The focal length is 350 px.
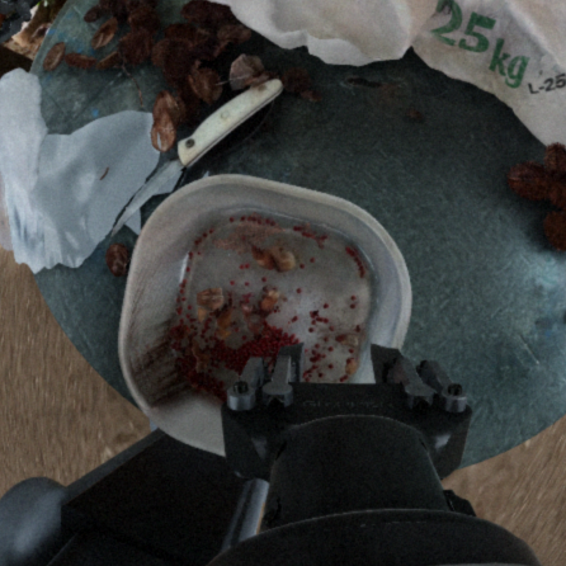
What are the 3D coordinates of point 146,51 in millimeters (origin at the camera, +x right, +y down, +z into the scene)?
(-158, -257, 316)

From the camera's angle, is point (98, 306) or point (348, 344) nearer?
point (348, 344)

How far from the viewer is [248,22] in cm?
24.8

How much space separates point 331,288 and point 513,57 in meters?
0.295

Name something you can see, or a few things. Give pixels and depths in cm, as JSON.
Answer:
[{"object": "white handled knife", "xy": [246, 107], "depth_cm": 30.3}, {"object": "plastic container", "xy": [330, 245], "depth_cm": 31.3}, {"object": "plastic bag", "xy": [29, 179], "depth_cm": 28.0}, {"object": "husk", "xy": [211, 79], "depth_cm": 31.4}]

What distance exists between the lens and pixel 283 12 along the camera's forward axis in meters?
0.289

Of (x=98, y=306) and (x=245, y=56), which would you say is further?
(x=98, y=306)

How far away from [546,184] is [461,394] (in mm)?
274

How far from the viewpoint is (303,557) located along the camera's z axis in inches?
1.35

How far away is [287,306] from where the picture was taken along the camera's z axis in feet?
1.048

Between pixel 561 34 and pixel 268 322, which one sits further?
pixel 268 322

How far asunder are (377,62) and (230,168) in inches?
7.34

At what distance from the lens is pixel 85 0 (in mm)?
340

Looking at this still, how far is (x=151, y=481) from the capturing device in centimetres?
34.1

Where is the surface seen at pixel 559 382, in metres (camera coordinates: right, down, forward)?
(0.305, 0.109, 0.295)

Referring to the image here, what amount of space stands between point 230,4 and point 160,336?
313mm

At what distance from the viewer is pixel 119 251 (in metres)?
0.329

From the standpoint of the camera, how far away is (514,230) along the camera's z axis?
297 millimetres
